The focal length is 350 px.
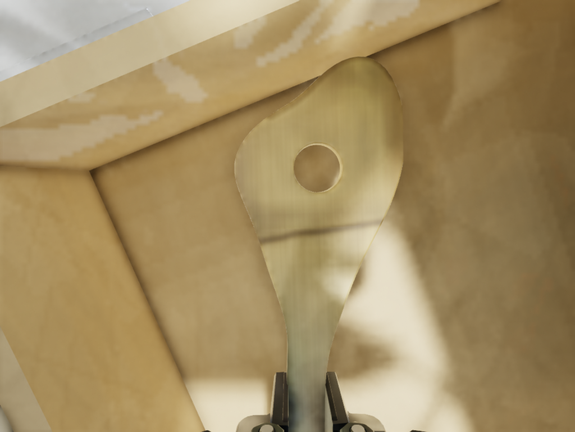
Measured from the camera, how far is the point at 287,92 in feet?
0.632

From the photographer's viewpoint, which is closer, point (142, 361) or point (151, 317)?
point (142, 361)

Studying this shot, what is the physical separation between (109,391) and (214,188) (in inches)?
4.30

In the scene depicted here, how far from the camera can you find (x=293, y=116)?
0.140 metres

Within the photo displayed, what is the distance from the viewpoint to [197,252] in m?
0.202

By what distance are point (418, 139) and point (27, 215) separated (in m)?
0.192

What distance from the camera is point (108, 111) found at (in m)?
0.126

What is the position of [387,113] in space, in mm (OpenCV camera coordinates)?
(40, -41, 140)

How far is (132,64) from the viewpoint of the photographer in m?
0.104

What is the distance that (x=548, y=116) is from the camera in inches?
7.61

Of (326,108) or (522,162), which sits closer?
(326,108)

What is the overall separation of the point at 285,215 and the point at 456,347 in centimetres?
14.4

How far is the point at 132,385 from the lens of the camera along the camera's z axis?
0.163 meters

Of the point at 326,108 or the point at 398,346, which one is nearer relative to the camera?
the point at 326,108

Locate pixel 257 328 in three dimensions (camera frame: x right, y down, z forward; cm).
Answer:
(-1.8, 6.7, 20.6)

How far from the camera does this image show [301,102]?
0.139 meters

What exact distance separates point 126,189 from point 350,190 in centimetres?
13.1

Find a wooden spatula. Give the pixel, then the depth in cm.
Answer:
[337, 241], 14.3 cm
